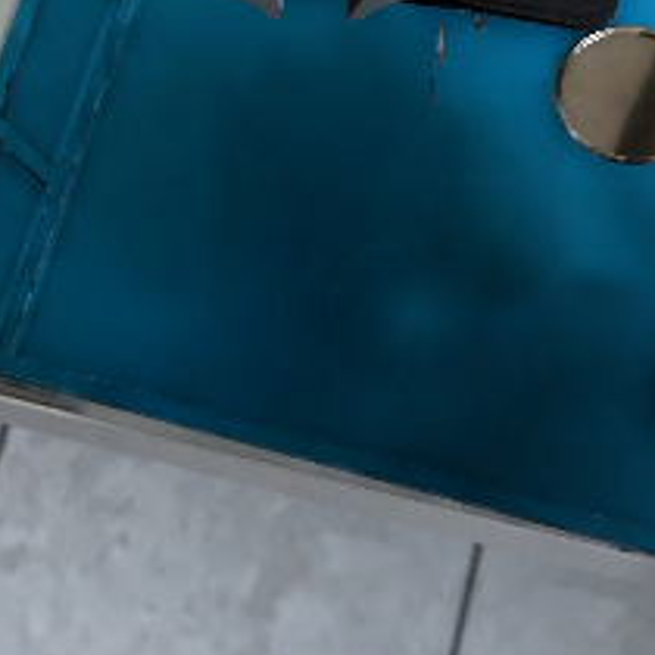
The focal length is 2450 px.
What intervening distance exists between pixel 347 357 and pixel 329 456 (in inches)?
1.29

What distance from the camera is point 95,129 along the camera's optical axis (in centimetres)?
75.2

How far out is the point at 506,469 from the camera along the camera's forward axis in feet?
2.342

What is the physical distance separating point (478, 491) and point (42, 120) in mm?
177

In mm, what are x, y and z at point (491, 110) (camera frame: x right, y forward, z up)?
(50, 758, 67)

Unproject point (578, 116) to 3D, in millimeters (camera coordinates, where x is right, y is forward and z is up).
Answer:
(77, 757, 64)

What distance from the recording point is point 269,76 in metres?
0.760

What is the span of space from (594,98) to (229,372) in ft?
0.471

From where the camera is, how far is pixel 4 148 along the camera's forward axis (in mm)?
747

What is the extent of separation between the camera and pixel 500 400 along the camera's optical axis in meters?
0.722

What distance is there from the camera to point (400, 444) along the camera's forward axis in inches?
28.18

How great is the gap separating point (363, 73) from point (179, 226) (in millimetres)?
77

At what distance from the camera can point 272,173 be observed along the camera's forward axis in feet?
2.454

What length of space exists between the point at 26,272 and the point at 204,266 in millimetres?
53

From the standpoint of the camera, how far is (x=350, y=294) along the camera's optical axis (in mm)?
733

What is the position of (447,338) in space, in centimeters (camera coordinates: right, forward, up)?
(3.5, 72.9, -0.3)

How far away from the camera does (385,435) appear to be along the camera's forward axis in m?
0.717
